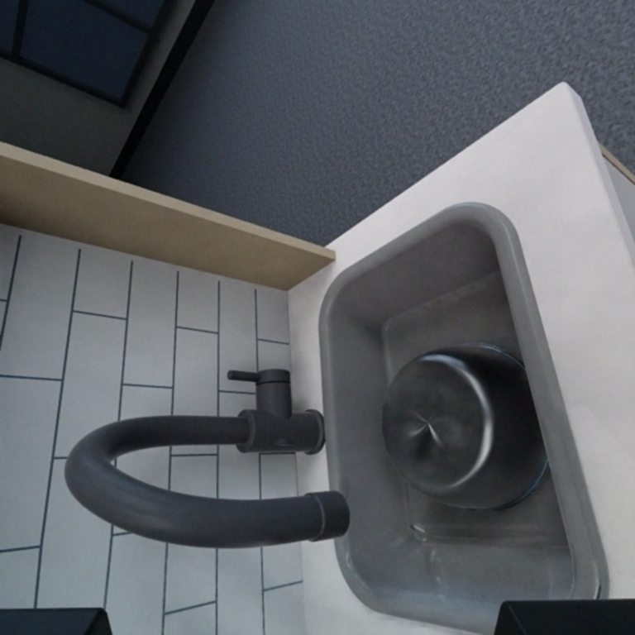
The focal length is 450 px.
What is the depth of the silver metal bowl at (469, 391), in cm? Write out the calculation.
Real span ≈ 11.1 cm
Edge pixels: (440, 348), (481, 512)
Apparent span = √((481 − 440)² + (512 − 348)²) = 169 px
Distance = focal length × real span / apparent span = 450 × 11.1 / 169 = 29.6 cm
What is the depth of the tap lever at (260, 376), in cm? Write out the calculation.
Real span ≈ 5.0 cm
Edge pixels: (227, 378), (290, 376)
Apparent span = √((290 − 227)² + (378 − 376)²) = 63 px
Distance = focal length × real span / apparent span = 450 × 5.0 / 63 = 35.7 cm
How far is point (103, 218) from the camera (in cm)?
30.7
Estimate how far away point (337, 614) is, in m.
0.319
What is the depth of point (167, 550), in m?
0.302
